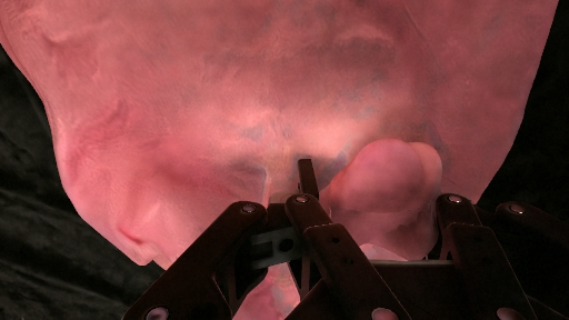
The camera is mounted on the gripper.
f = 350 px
Operator: How much further from the camera does the surface at x=5, y=73 appear to be than the surface at x=315, y=277?
Robot: About 3.1 in
Operator: distance the surface at x=315, y=277 and the surface at x=131, y=203
Robot: About 3.9 in
Operator: Could you check if the surface at x=183, y=201 is closer to the camera than 10 in? True or false?
Robot: True
Operator: Which of the surface at x=492, y=103 or the surface at x=31, y=205 is the shorter distance from the camera?
Robot: The surface at x=492, y=103
Operator: What's the distance from my viewpoint to the surface at x=131, y=203?
Robot: About 6.4 in
